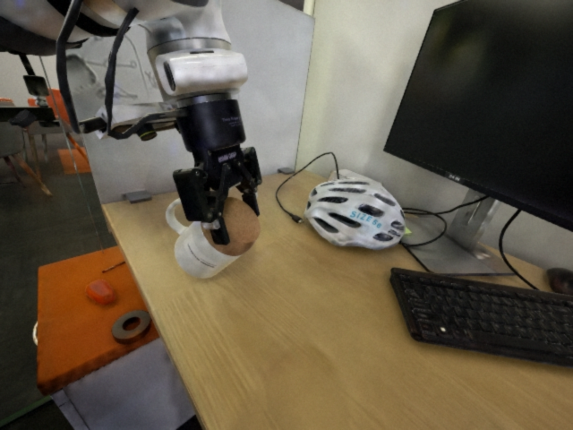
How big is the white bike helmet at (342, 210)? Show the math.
Physical size: about 23.0 cm
Edges: (306, 207), (404, 217)
Size in pixels = sqrt((404 - 306)^2 + (217 - 207)^2) = 99 px
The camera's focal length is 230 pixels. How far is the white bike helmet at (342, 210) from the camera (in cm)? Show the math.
Depth = focal length * physical size / size in pixels = 230 * 23.0 / 99 = 53.4 cm
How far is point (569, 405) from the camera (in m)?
0.286
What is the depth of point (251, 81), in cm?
74.7
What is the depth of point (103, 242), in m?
1.631
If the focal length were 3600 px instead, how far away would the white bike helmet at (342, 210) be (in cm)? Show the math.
Depth = focal length * physical size / size in pixels = 3600 * 23.0 / 99 = 836.4 cm
